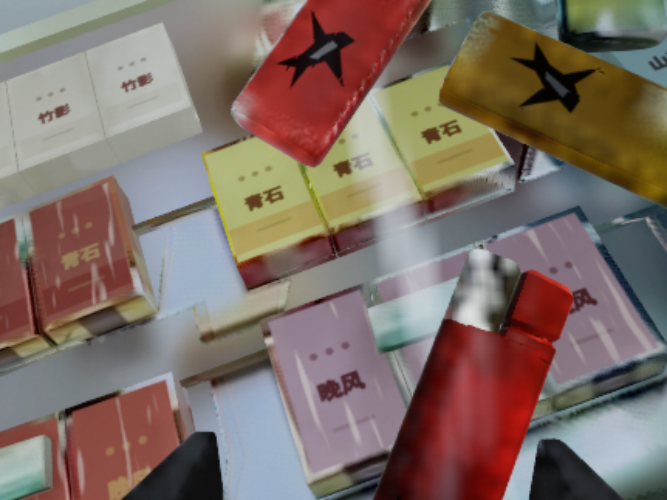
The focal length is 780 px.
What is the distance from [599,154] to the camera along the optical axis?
0.534ft

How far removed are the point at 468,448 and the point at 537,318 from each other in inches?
1.15

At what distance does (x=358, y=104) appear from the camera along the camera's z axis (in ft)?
0.568

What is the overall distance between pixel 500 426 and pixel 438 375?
15 millimetres

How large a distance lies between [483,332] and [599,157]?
4.5cm

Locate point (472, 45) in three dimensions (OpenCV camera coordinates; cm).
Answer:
(3.0, -4.4, 17.0)

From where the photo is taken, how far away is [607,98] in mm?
165

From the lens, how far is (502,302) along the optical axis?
0.155m

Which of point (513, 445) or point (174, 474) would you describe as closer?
point (174, 474)

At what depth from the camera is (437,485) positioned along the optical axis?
146 mm

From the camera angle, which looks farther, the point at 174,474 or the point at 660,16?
the point at 660,16

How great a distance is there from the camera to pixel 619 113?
0.164 metres

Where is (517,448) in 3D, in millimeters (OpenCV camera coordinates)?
(36, 38, 149)

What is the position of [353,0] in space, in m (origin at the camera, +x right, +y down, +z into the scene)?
(0.004, -0.055, 0.175)

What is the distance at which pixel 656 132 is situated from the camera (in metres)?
0.162

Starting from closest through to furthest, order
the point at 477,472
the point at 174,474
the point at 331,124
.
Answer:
the point at 174,474, the point at 477,472, the point at 331,124

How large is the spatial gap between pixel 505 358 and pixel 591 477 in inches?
2.44

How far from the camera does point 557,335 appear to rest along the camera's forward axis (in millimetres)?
154

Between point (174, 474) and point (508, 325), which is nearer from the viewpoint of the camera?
point (174, 474)

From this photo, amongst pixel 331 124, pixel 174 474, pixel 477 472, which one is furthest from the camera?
pixel 331 124

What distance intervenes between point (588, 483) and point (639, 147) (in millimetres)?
94

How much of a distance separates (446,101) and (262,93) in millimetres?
40

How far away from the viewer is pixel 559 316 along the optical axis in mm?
154
